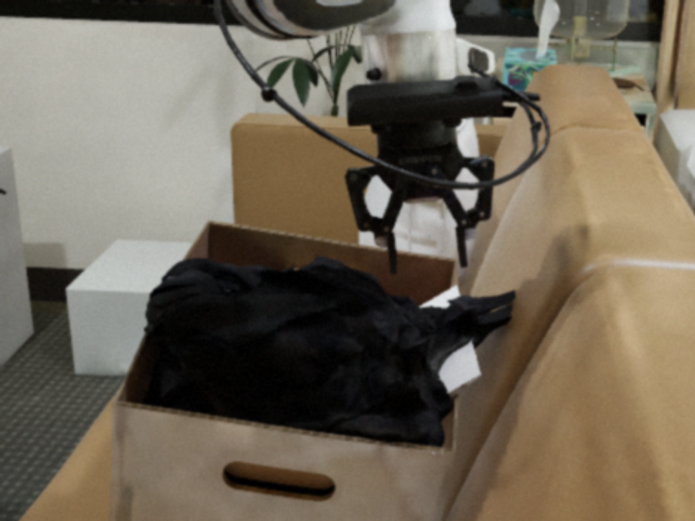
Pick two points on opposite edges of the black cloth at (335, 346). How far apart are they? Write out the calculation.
True size ≈ 30.4 cm
Edge pixels: (145, 317), (443, 363)
Size in pixels = √((443 − 145)² + (363 − 317)²) = 302 px
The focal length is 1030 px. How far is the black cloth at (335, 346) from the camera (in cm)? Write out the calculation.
Depth = focal length × true size / size in pixels = 1030 × 30.4 / 302 = 103.7 cm
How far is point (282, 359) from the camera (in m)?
0.98
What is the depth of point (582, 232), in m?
1.04
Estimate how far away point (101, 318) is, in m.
2.51
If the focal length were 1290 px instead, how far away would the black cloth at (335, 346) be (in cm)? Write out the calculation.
Depth = focal length × true size / size in pixels = 1290 × 30.4 / 302 = 129.9 cm
